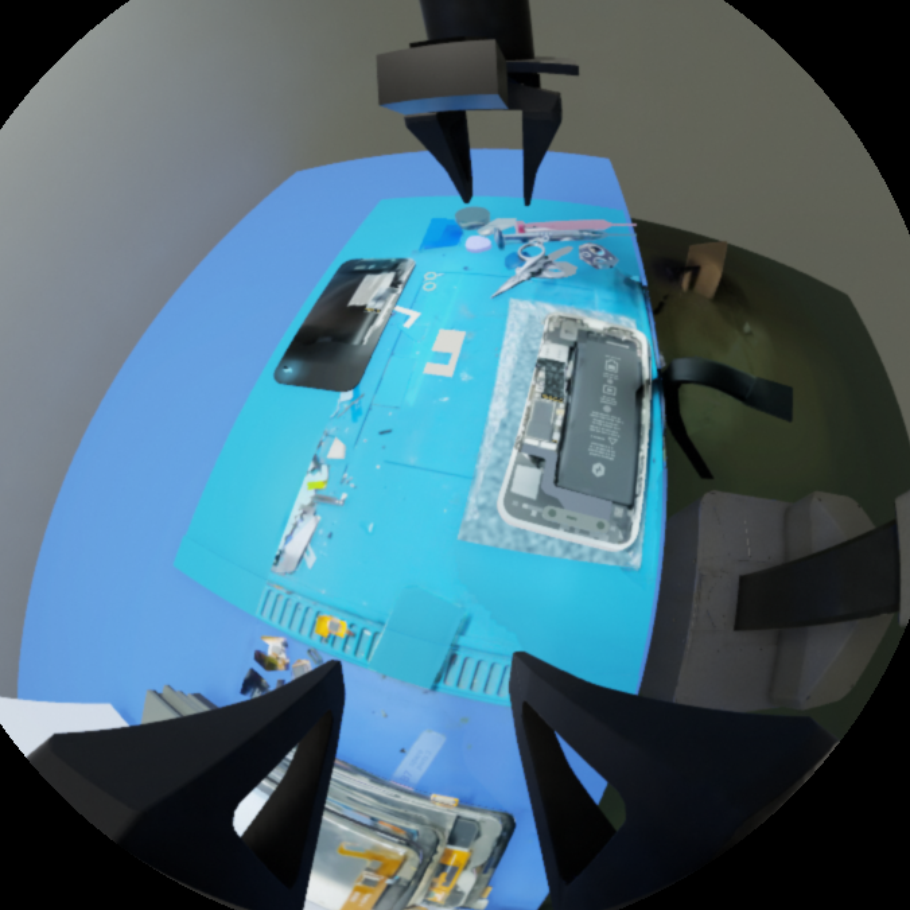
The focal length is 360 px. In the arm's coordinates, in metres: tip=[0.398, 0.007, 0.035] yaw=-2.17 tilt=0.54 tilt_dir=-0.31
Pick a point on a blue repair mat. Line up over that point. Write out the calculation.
Blue repair mat: at (405, 609)
Where the gripper would land: (454, 648)
Error right in the image ~ -0.023 m
Error up in the image ~ 0.019 m
Image right, in the arm's axes = (cos(yaw), sin(yaw)) = (cos(-2.17), sin(-2.17)) = (-0.564, -0.826)
Image up, in the arm's axes = (-sin(yaw), cos(yaw)) = (0.826, -0.564)
Move = error right * image right + error up * image up = -0.023 * (-0.564, -0.826) + 0.019 * (0.826, -0.564) = (0.029, 0.008) m
Target = tip + move = (0.398, 0.007) + (0.029, 0.008) = (0.427, 0.015) m
Distance to move = sqrt(0.029**2 + 0.008**2) = 0.030 m
Already lined up (within 0.02 m)? 0.030 >= 0.02, so no
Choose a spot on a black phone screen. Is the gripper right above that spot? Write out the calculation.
Black phone screen: at (357, 330)
Where the gripper would land: (454, 648)
Error right in the image ~ -0.064 m
Error up in the image ~ 0.206 m
Image right, in the arm's axes = (cos(yaw), sin(yaw)) = (cos(-2.17), sin(-2.17)) = (-0.564, -0.826)
Image up, in the arm's axes = (-sin(yaw), cos(yaw)) = (0.826, -0.564)
Move = error right * image right + error up * image up = -0.064 * (-0.564, -0.826) + 0.206 * (0.826, -0.564) = (0.206, -0.063) m
Target = tip + move = (0.398, 0.007) + (0.206, -0.063) = (0.604, -0.056) m
Distance to move = sqrt(0.206**2 + (-0.063)**2) = 0.215 m
Lined up (within 0.02 m)? 0.215 >= 0.02, so no
